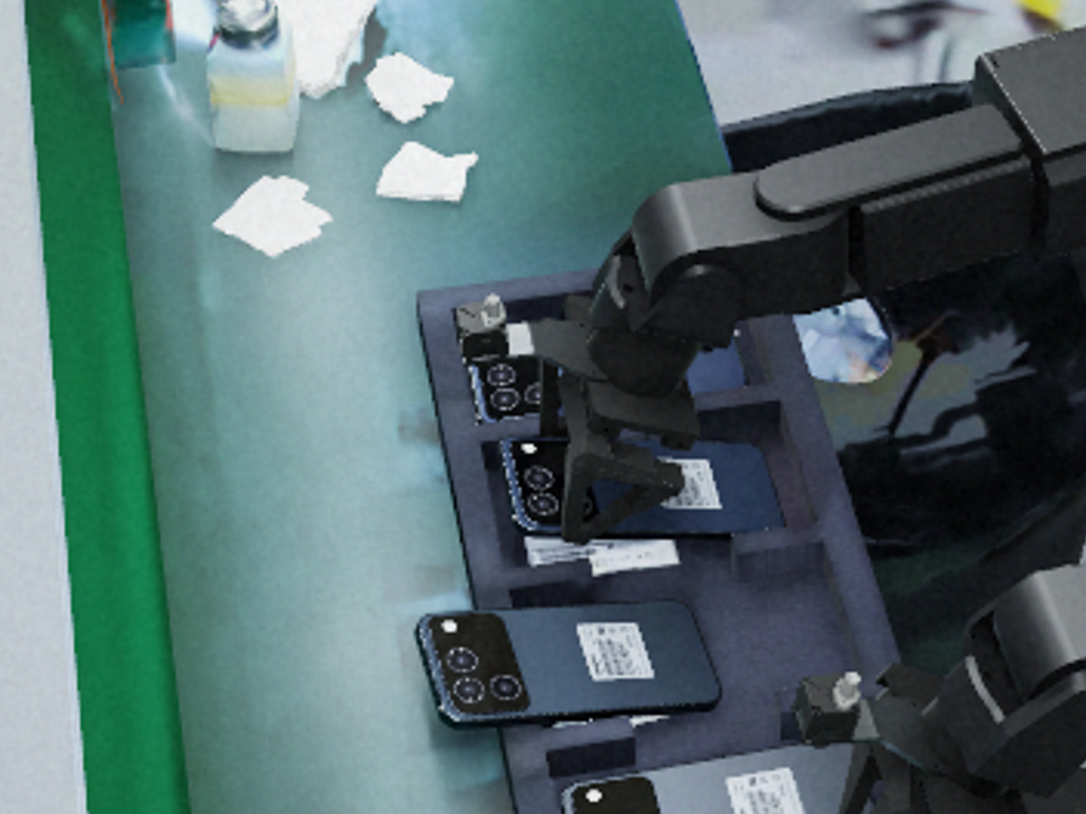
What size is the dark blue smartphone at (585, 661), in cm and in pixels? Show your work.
Real size: about 16.2 cm
Endpoints: (426, 673), (709, 652)
Size in the image = sqrt((709 - 426)^2 + (673 - 652)^2) = 284 px
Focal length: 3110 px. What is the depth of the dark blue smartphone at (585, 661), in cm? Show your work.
Depth = focal length * real size / size in the image = 3110 * 16.2 / 284 = 177.4 cm
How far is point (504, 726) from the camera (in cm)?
165.0
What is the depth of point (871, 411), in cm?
235.2
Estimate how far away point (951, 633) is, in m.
2.297
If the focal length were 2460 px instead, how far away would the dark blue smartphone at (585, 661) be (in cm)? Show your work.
Depth = focal length * real size / size in the image = 2460 * 16.2 / 284 = 140.3 cm
